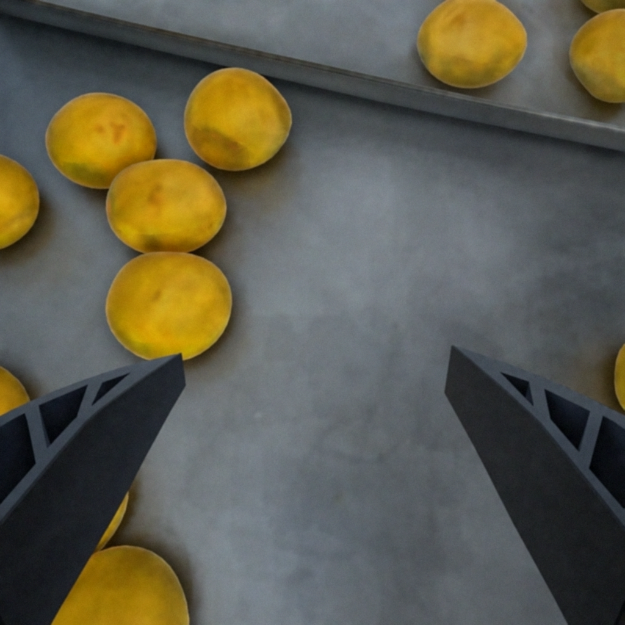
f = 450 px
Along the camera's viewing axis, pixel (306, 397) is 10.0 inches out.
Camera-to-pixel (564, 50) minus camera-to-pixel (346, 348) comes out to 3.5 inches.
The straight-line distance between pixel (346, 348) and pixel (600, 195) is 8.2 inches.
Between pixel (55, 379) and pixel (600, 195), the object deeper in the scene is pixel (600, 195).
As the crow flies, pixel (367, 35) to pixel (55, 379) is 13.3 inches.
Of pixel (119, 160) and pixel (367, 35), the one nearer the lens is pixel (119, 160).
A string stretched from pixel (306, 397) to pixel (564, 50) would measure 13.4 inches.
